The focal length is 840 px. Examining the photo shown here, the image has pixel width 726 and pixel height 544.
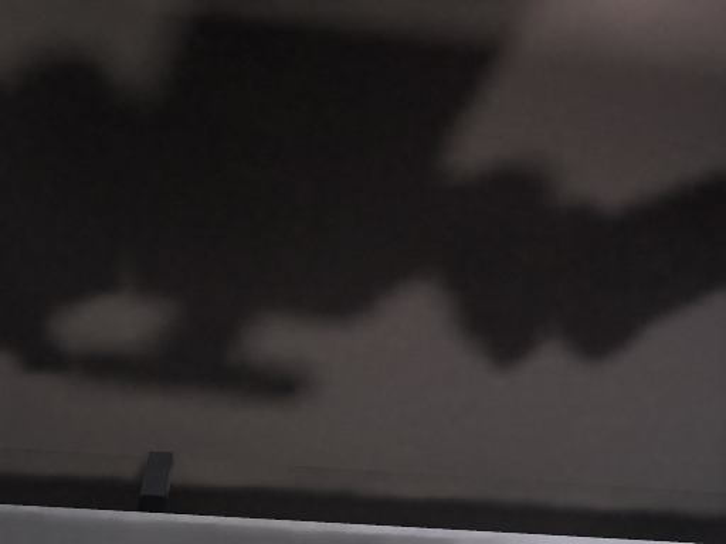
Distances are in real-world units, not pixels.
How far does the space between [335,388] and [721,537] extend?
797 millimetres

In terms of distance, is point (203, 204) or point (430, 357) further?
point (430, 357)

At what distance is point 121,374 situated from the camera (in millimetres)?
1165

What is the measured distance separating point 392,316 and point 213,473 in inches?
18.03

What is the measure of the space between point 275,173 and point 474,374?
1.411ft

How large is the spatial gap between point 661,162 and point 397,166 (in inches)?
11.28

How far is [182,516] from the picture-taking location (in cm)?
113.4

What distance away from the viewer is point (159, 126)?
0.882 m

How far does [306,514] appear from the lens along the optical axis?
4.693ft

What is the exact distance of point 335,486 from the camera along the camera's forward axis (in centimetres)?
136.9

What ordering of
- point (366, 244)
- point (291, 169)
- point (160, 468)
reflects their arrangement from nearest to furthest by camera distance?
point (291, 169)
point (366, 244)
point (160, 468)

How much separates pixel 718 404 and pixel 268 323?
2.164ft

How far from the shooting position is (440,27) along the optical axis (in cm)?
80.5

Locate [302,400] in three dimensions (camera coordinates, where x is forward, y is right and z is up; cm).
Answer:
(120.8, -8.6, -18.4)

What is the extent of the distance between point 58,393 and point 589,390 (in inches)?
29.53

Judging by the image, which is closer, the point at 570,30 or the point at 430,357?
the point at 570,30

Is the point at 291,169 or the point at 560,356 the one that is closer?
the point at 291,169

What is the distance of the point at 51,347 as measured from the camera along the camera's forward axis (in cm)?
112.5

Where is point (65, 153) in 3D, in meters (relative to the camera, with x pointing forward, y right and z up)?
(0.905, -0.318, 0.127)

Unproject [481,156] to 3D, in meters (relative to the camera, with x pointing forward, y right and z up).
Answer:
(0.911, 0.128, 0.125)

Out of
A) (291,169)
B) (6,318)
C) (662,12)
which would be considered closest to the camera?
(662,12)

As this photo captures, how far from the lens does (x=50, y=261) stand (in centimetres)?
101.5

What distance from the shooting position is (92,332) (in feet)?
3.623
